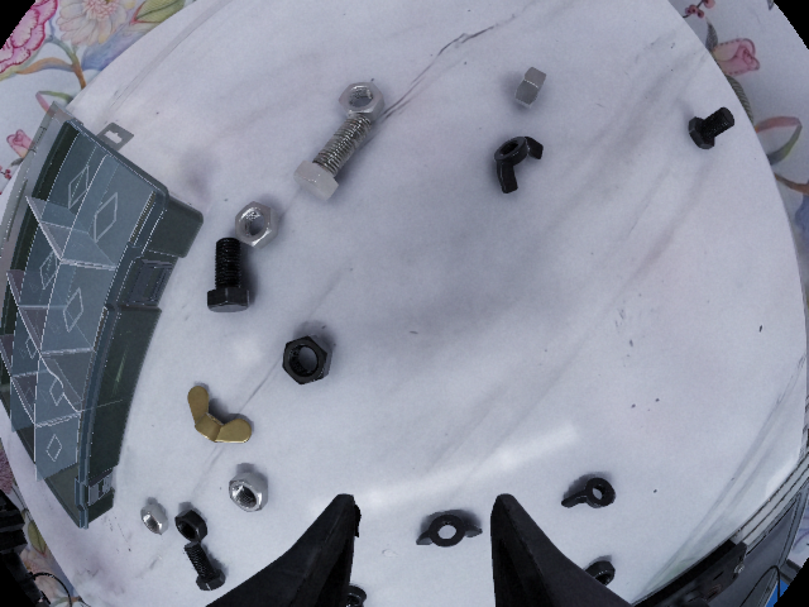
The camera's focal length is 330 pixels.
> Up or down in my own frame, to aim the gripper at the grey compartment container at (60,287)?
up
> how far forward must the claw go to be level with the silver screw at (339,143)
approximately 11.0 cm
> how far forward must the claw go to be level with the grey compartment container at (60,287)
approximately 5.0 cm
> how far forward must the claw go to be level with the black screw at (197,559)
approximately 2.3 cm
